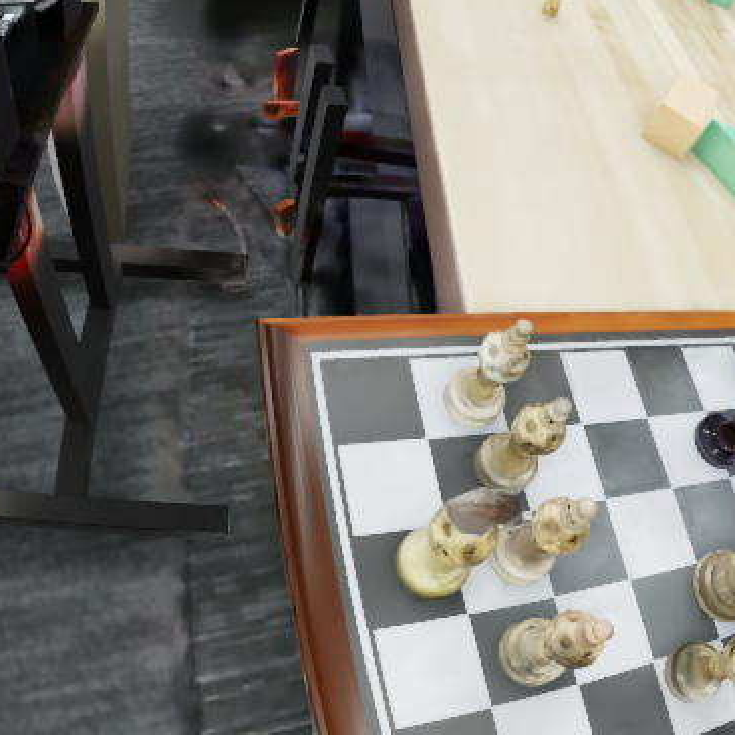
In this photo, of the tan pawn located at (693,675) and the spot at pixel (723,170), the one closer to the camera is the tan pawn located at (693,675).
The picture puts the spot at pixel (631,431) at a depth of 32.6cm.
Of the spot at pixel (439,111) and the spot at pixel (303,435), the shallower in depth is the spot at pixel (303,435).
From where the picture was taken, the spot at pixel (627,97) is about 51.5cm away.
